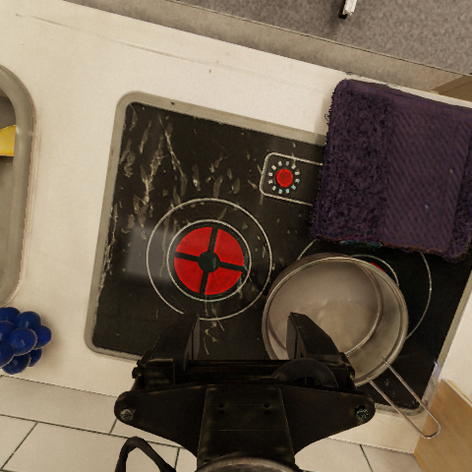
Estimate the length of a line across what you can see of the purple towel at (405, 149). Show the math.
Physical size ≈ 10.0 cm
Opposite edges: (386, 246), (417, 95)
Size in the image = sqrt((417 - 386)^2 + (246 - 95)^2) = 154 px
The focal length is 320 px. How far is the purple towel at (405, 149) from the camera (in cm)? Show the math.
Depth = focal length * physical size / size in the image = 320 * 10.0 / 154 = 20.8 cm
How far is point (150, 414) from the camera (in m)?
0.126
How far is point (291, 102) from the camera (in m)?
0.219
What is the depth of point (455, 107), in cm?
21.5
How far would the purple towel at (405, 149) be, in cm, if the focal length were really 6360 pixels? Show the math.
Depth = focal length * physical size / size in the image = 6360 * 10.0 / 154 = 413.0 cm
